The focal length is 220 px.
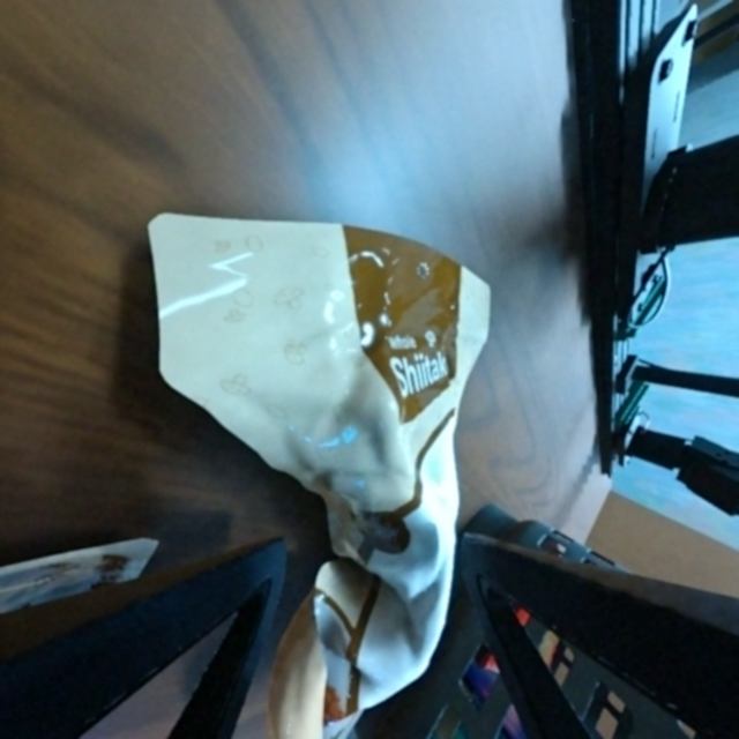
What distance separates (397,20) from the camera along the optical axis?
0.254 feet

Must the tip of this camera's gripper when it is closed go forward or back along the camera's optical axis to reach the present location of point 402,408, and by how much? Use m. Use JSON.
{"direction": "back", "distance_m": 0.017}

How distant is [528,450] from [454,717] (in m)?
0.212

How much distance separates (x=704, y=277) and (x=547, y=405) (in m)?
1.576

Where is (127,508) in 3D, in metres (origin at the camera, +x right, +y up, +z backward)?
(-0.076, -0.044, -0.069)

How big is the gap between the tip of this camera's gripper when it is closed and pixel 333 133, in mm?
143

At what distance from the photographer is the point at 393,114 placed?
84 millimetres

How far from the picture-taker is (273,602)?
0.209 feet

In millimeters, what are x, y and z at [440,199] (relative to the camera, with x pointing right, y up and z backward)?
(34, 81, -105)

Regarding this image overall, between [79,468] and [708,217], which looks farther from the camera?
[708,217]

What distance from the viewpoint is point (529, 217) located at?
146 millimetres

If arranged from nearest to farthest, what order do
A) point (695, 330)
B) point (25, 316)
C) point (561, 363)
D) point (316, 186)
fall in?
point (25, 316)
point (316, 186)
point (561, 363)
point (695, 330)

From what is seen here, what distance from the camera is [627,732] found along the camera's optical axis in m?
0.266

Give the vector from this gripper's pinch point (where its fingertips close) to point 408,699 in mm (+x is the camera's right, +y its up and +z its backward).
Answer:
(23, -150, -67)

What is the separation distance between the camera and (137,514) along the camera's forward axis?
71 millimetres

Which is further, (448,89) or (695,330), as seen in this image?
(695,330)

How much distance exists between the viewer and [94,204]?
0.052 meters

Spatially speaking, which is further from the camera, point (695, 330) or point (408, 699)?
point (695, 330)

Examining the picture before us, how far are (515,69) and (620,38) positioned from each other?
7.0 cm

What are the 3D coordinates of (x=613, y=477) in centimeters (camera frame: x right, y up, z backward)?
(93.4, -41.3, -83.9)

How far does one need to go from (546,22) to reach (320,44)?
142 millimetres

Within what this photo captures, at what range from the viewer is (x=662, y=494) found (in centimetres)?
75.0

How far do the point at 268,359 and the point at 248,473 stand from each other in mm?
61

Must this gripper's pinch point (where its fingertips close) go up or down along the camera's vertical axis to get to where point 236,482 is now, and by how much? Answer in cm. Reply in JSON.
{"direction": "up", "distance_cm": 1.9}

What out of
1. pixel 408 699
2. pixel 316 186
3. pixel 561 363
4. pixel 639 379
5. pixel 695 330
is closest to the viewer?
pixel 316 186

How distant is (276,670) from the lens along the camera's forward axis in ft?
0.251

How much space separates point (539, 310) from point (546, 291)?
0.052 feet
